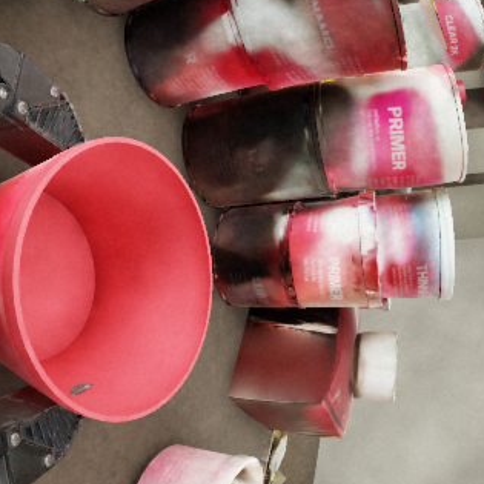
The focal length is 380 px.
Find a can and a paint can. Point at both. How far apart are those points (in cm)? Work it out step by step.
Can: pixel (312, 23), depth ~ 21.9 cm
Paint can: pixel (278, 125), depth ~ 29.6 cm
Gap in the image plane ~ 5.4 cm
Depth gap = 29.6 - 21.9 = 7.7 cm
Distance = sqrt(gap in the image plane**2 + depth gap**2) = sqrt(5.4**2 + 7.7**2) = 9.4 cm
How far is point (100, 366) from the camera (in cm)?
17.5
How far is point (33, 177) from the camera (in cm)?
11.1
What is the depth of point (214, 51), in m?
0.251
